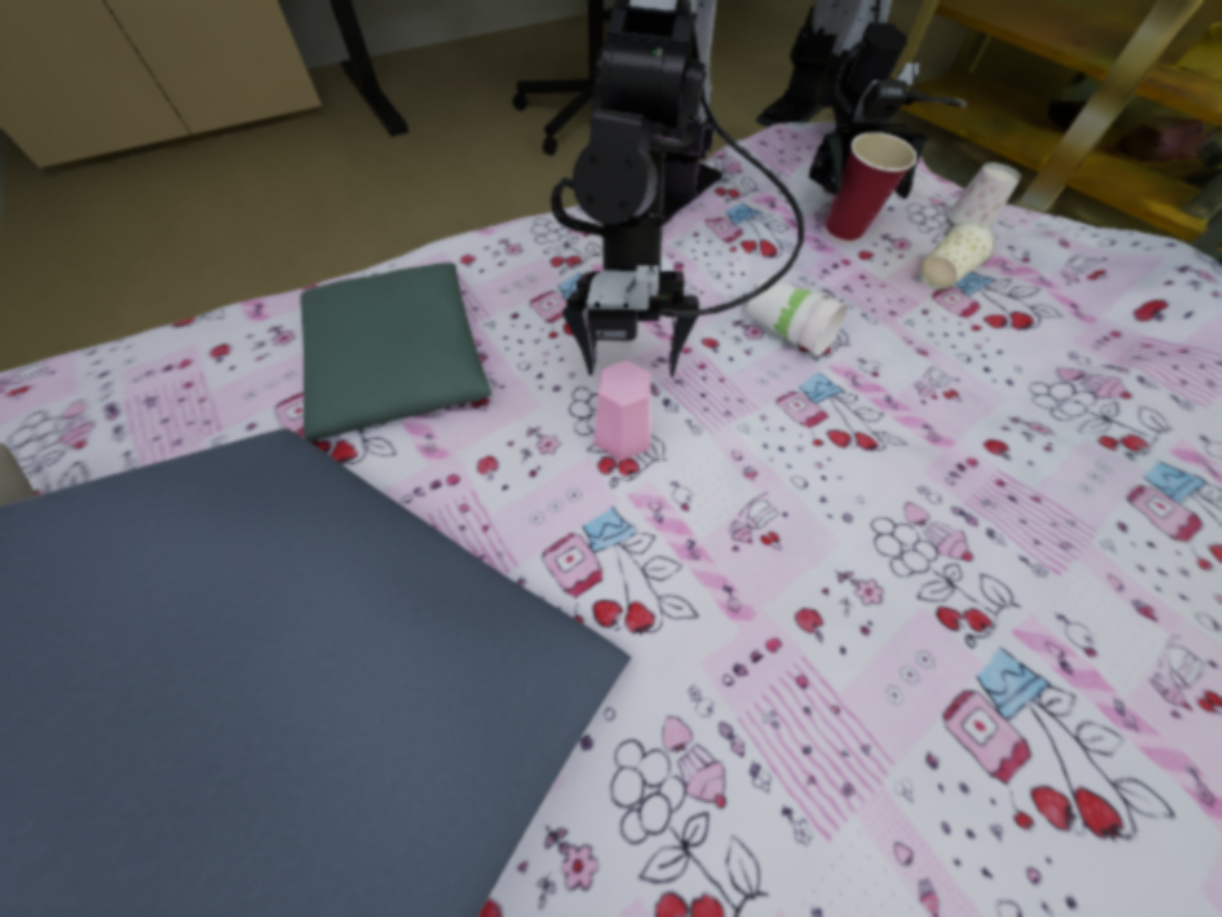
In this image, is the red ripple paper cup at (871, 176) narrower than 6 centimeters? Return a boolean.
False
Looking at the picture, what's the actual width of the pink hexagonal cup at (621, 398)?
It measures about 5 centimeters.
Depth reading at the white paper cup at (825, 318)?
The white paper cup at (825, 318) sits about 60 centimeters away.
